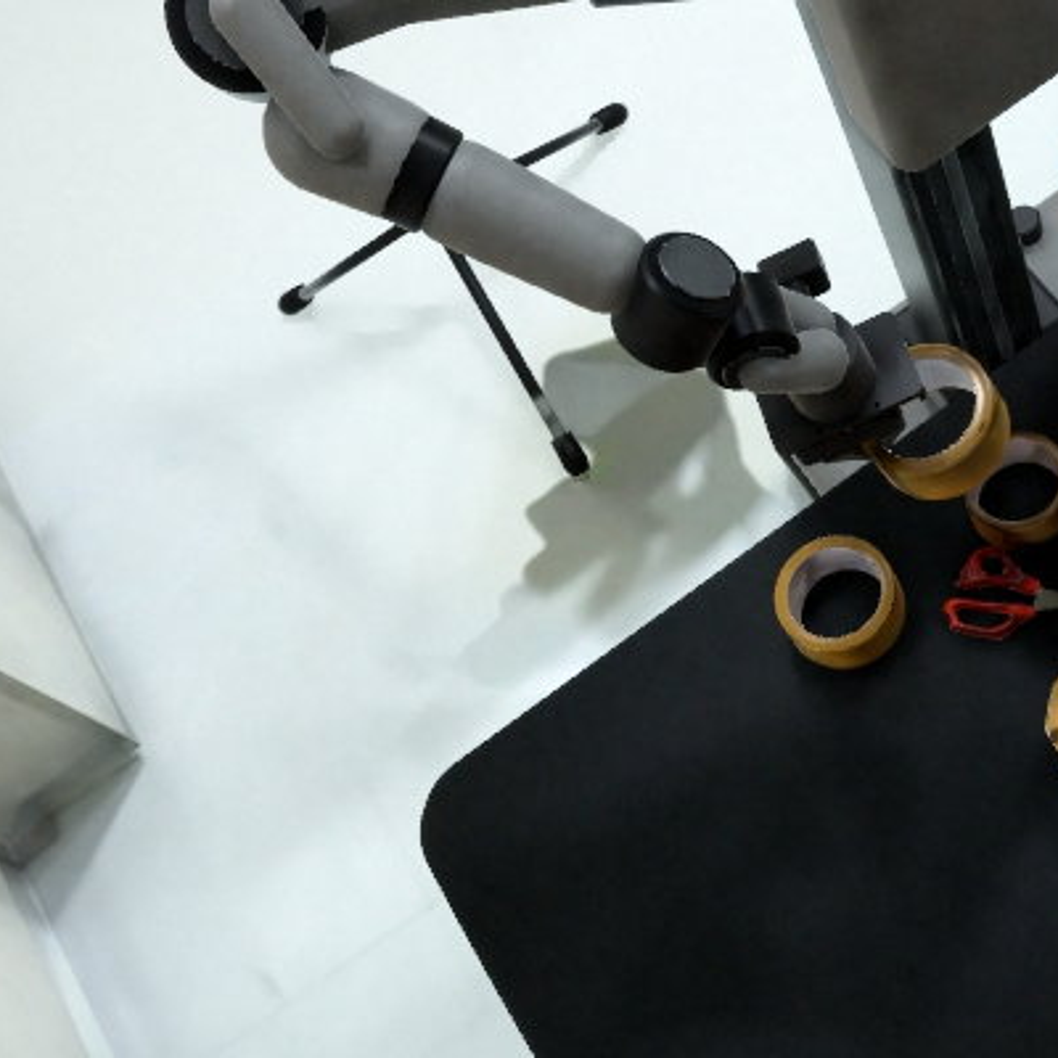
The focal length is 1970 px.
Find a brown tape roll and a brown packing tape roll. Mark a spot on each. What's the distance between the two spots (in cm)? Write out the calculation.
Brown tape roll: pixel (876, 636), depth ≈ 150.0 cm
Brown packing tape roll: pixel (1024, 538), depth ≈ 150.8 cm
Difference in the image plane ≈ 13.7 cm
Depth difference = 150.8 - 150.0 = 0.8 cm
Distance = √(difference in the image plane² + depth difference²) = √(13.7² + 0.8²) = 13.7 cm
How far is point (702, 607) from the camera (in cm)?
159.7
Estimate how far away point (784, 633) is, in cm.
156.8
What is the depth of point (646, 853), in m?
1.53
